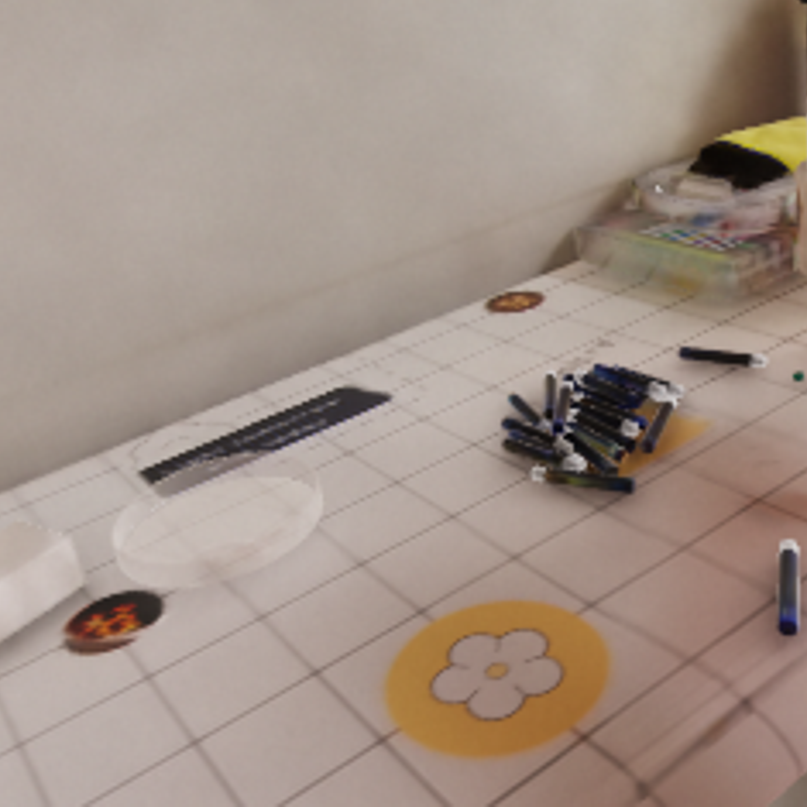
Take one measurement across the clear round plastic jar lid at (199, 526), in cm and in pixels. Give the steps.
Real size ≈ 9.9 cm
Edges: (117, 554), (319, 487)
Size in pixels = √((319 - 117)² + (554 - 487)²) = 213 px
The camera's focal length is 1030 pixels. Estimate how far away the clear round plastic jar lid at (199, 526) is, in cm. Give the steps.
Depth = focal length × real size / size in pixels = 1030 × 9.9 / 213 = 47.9 cm
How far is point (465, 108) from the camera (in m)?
0.70
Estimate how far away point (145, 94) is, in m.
0.57
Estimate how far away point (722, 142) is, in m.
0.77
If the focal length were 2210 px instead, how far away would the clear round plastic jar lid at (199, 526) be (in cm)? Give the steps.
Depth = focal length × real size / size in pixels = 2210 × 9.9 / 213 = 102.7 cm
